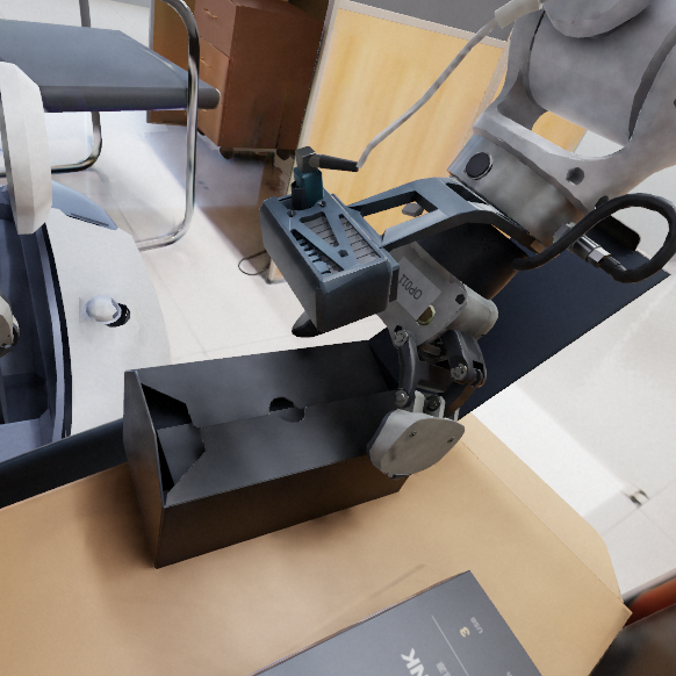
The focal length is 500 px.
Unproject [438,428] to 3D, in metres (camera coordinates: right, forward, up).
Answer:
(0.054, 0.270, -0.049)

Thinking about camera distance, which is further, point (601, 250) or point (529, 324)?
point (529, 324)

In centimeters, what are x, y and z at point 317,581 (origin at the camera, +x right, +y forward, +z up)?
(-1.3, 30.0, -15.1)

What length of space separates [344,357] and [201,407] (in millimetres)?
115

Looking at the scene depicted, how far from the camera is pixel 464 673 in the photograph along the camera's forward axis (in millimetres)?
216

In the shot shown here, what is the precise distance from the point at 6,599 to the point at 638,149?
370 mm

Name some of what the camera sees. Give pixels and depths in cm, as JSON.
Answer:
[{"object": "black box", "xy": [308, 464], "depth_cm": 28.0}]

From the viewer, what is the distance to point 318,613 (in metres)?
0.29

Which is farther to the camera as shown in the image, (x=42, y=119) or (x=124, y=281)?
(x=124, y=281)

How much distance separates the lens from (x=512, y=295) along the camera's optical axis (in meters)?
0.36

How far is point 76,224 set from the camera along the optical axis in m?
0.82

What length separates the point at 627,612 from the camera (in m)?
0.35

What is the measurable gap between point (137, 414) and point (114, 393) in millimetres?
388

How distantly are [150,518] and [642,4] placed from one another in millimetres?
329

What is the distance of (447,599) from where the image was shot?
24.0 cm

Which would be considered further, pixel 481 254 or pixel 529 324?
pixel 529 324

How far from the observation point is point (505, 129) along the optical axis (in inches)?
9.38

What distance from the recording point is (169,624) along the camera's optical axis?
0.26 metres
